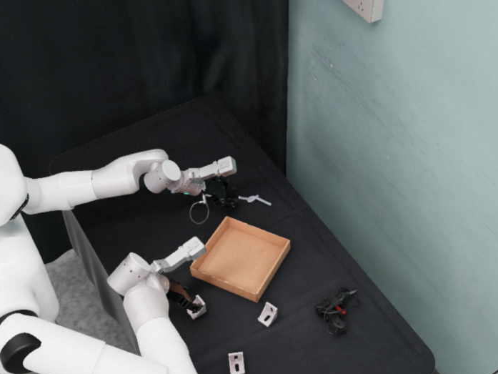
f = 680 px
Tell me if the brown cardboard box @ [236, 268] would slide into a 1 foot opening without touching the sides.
yes
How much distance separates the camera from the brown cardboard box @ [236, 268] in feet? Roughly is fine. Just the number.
6
